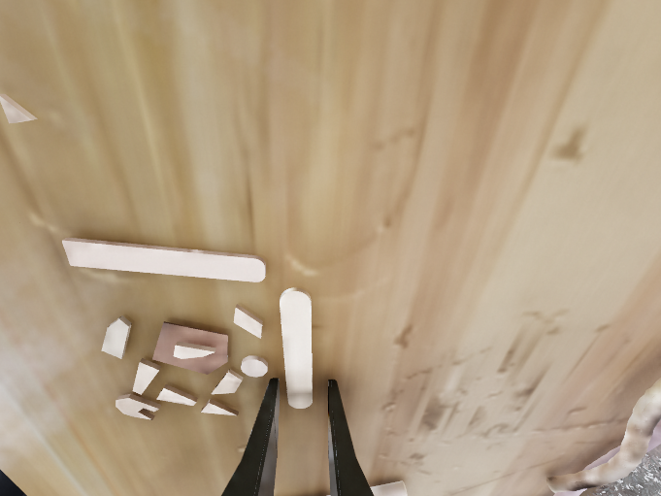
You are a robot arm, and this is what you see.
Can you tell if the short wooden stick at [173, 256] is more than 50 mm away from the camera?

Yes.

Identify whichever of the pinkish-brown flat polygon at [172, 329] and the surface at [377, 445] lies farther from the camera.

The surface at [377, 445].

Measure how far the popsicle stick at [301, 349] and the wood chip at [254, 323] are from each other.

20 mm.

